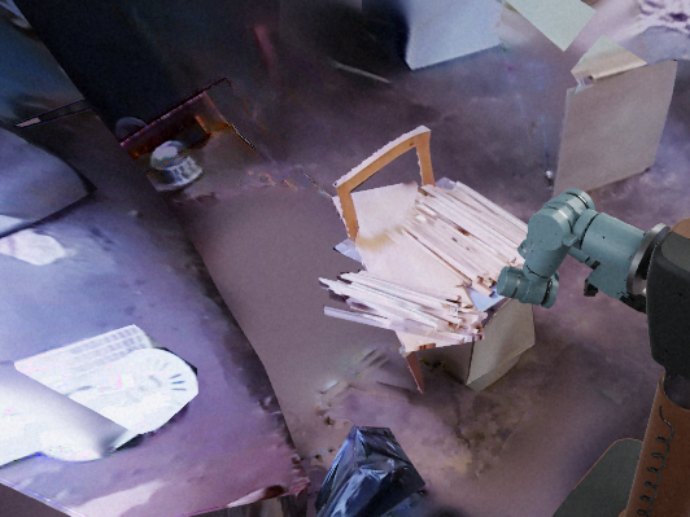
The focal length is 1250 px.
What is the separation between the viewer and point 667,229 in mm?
2737

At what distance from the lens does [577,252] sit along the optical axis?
3.244 m

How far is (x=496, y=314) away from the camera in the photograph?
379.3 centimetres

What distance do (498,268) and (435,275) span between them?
0.615 feet

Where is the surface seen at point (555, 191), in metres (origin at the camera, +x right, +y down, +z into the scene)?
(0.780, -0.250, 4.635)

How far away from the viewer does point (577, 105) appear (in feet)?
14.484

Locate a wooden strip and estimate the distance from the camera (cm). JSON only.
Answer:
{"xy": [467, 241], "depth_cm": 373.5}

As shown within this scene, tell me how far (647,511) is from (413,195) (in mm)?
1325

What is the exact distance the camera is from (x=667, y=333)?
2.697 metres

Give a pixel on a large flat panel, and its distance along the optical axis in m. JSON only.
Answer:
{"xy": [607, 113], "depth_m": 4.509}

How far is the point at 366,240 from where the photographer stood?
12.404 ft

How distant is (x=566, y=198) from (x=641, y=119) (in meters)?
1.915

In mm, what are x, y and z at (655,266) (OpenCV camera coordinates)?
(650, 16, 2624)

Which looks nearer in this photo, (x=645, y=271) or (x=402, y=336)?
(x=645, y=271)

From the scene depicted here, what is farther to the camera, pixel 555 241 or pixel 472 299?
pixel 472 299

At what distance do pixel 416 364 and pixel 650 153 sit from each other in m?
1.468

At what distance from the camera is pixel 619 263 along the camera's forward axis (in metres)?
2.739

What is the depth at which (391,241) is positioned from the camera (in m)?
3.776

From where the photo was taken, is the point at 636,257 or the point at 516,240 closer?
the point at 636,257
